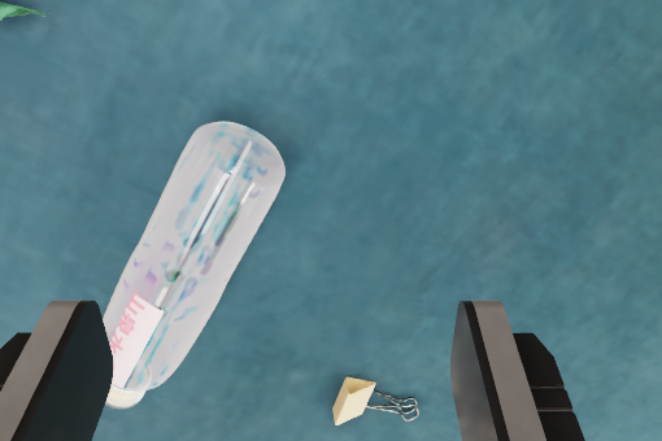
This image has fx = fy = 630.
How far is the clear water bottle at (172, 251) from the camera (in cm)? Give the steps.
True size ≈ 5.0 cm
Endpoints: (141, 236), (228, 280)
Apparent size = √((228 - 141)² + (280 - 236)²) = 97 px
Depth = focal length × true size / apparent size = 630 × 5.0 / 97 = 32.5 cm
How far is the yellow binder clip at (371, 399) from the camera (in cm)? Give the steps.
True size ≈ 5.5 cm
Endpoints: (335, 401), (413, 397)
Apparent size = √((413 - 335)² + (401 - 397)²) = 78 px
Depth = focal length × true size / apparent size = 630 × 5.5 / 78 = 44.4 cm
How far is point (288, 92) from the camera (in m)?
0.33
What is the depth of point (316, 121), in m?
0.34
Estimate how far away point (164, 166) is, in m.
0.34
